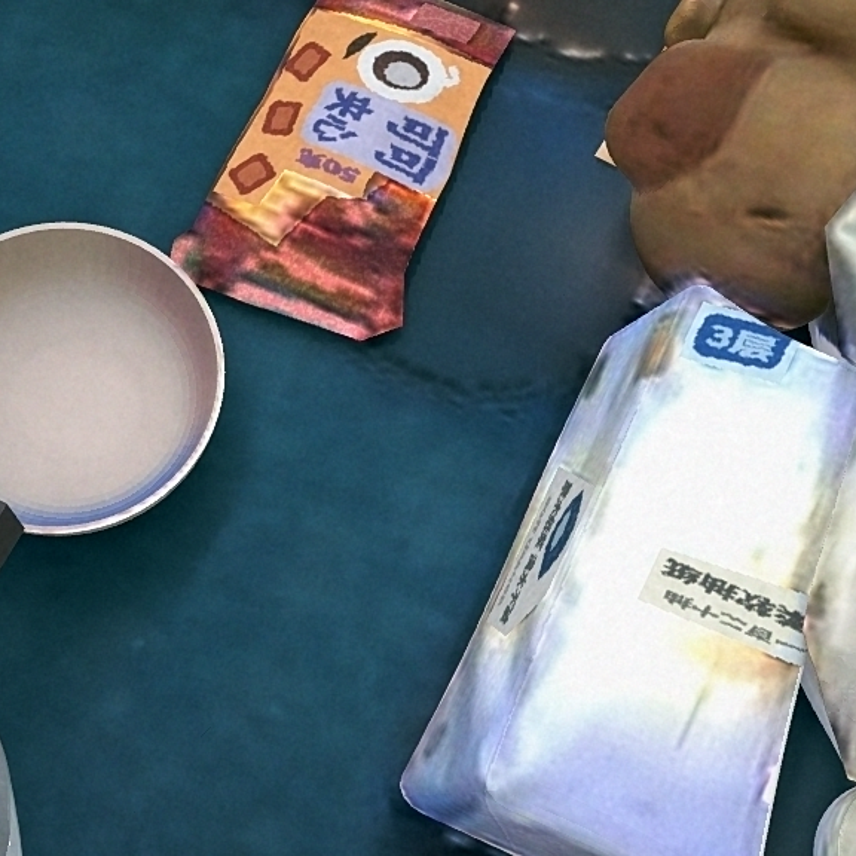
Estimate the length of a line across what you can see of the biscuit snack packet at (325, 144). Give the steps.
True size ≈ 8.7 cm
Edge pixels: (251, 115), (442, 189)
Size in pixels = √((442 - 251)² + (189 - 115)²) = 205 px
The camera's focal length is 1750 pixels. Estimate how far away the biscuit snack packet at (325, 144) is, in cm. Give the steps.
Distance from the camera = focal length × true size / size in pixels = 1750 × 8.7 / 205 = 74.3 cm
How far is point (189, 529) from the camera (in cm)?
69.6
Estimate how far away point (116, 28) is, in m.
0.76
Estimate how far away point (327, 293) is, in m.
0.71
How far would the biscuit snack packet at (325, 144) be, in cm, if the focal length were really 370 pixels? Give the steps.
Distance from the camera = focal length × true size / size in pixels = 370 × 8.7 / 205 = 15.7 cm
